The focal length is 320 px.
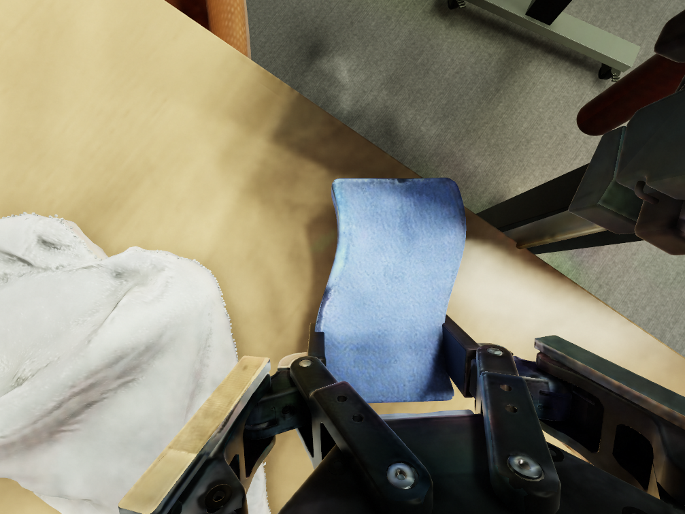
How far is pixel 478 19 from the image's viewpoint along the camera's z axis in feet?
3.390

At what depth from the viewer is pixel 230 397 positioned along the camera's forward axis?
0.091 metres

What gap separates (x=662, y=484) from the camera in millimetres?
75

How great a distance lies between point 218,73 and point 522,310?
0.248 meters

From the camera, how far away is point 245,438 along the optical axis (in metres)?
0.110

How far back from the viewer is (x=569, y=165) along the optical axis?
1007mm

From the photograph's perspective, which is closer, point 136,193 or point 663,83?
point 663,83

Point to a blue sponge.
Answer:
(424, 241)

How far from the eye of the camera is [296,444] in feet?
0.622

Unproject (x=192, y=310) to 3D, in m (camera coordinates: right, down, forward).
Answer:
(-0.073, 0.026, 0.150)

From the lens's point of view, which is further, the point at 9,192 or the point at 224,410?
the point at 9,192

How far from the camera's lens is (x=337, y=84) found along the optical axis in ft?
3.258

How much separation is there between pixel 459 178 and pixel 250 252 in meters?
0.922

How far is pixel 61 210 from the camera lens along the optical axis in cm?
19.4

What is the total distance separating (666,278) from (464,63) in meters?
0.887

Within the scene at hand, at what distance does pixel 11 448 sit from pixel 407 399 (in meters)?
0.175

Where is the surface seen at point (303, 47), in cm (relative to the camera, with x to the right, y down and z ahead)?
(-13.0, -66.4, 99.8)

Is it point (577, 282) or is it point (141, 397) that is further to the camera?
point (577, 282)
